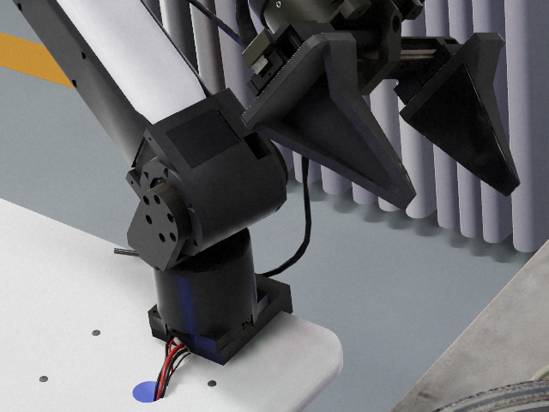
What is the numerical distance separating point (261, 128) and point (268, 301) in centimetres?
33.8

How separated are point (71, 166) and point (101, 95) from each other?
163.2 centimetres

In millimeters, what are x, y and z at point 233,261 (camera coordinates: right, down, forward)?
(-24, 33, 1212)

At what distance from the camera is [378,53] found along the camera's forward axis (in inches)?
38.63

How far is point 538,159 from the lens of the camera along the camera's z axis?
243.4 centimetres

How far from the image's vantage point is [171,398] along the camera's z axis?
1220 millimetres

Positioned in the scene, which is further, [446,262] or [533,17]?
[446,262]

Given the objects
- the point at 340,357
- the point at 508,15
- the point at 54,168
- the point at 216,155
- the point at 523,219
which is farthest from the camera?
the point at 54,168

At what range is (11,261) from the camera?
133.9 centimetres

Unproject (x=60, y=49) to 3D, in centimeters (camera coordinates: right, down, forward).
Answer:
(-12.6, -9.2, 121.6)

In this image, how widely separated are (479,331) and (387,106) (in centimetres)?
127.4

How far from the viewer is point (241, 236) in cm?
123.0

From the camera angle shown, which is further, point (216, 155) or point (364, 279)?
point (364, 279)

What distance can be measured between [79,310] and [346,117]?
402 mm

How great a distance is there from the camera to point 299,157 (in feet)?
8.691

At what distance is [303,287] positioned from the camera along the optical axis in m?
2.547

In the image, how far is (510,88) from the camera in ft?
7.804

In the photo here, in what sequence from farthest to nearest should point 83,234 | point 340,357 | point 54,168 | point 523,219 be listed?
point 54,168 > point 523,219 > point 83,234 > point 340,357

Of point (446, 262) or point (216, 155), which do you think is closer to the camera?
point (216, 155)

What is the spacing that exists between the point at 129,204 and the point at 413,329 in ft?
1.552

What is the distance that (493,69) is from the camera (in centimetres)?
102.5

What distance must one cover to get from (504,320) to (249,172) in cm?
19.9

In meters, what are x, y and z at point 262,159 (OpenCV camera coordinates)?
(-0.007, -0.027, 1.177)
